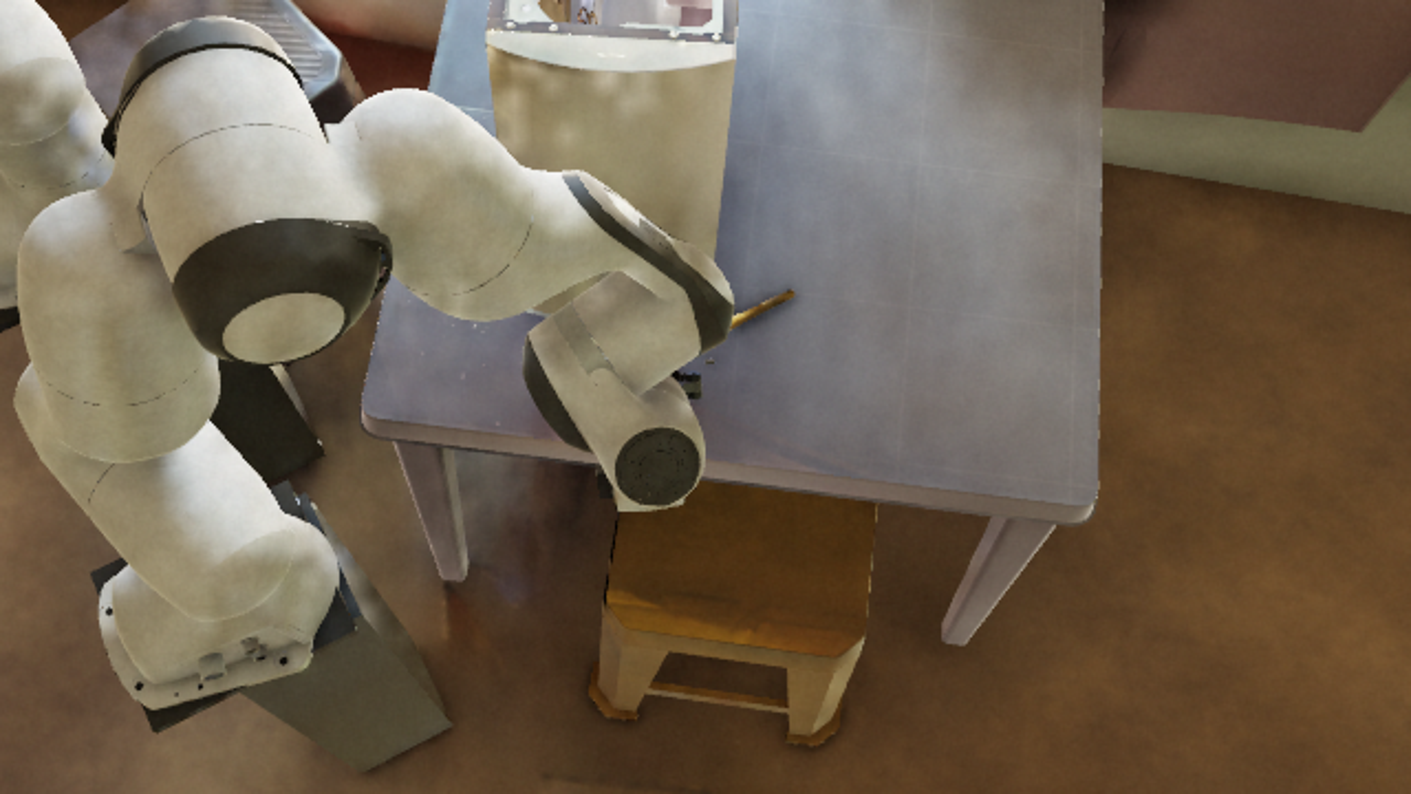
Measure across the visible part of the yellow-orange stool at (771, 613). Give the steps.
Physical size ≈ 30.3 cm
Opposite edges: (604, 590), (865, 627)
Size in pixels = √((865 - 604)² + (627 - 590)²) = 264 px
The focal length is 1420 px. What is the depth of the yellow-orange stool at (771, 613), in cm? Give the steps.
Depth = focal length × physical size / size in pixels = 1420 × 30.3 / 264 = 163.0 cm
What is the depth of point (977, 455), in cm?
146.0
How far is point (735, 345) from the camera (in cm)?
149.5
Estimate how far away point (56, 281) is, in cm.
80.5
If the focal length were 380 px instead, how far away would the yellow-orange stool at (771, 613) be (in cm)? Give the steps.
Depth = focal length × physical size / size in pixels = 380 × 30.3 / 264 = 43.6 cm
